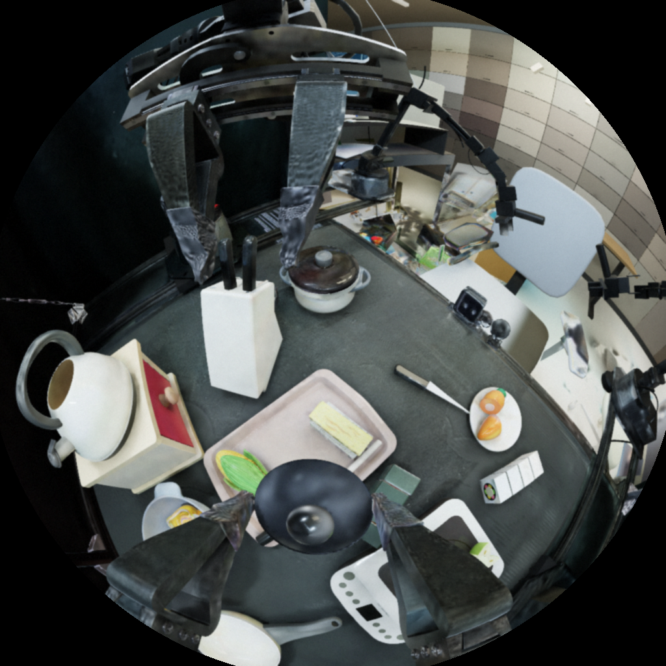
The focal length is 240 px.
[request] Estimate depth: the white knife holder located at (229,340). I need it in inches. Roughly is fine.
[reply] Roughly 10 inches.
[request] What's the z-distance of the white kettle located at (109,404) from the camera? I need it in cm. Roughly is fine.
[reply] 15 centimeters, roughly.
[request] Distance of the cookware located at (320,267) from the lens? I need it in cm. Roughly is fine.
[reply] 35 centimeters.
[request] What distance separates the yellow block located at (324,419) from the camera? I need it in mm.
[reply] It's about 261 millimeters away.
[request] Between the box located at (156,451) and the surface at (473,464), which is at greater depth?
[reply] The surface at (473,464) lies farther out.
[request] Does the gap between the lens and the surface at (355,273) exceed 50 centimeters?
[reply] no
